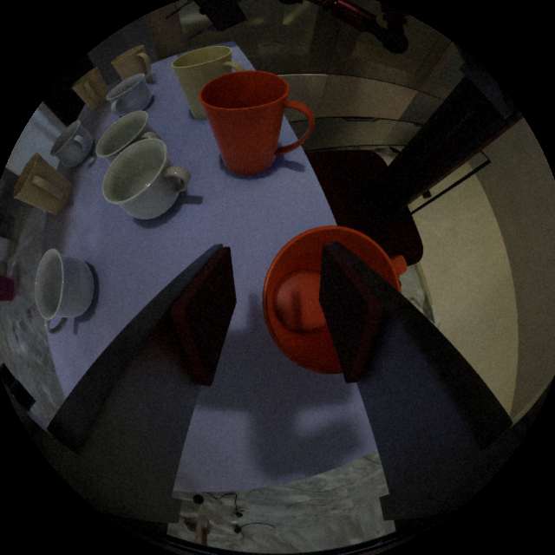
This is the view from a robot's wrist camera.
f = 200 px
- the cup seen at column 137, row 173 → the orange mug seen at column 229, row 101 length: 0.14 meters
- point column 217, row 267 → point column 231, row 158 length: 0.19 meters
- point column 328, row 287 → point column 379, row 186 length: 0.75 meters
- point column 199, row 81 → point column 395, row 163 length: 0.60 meters
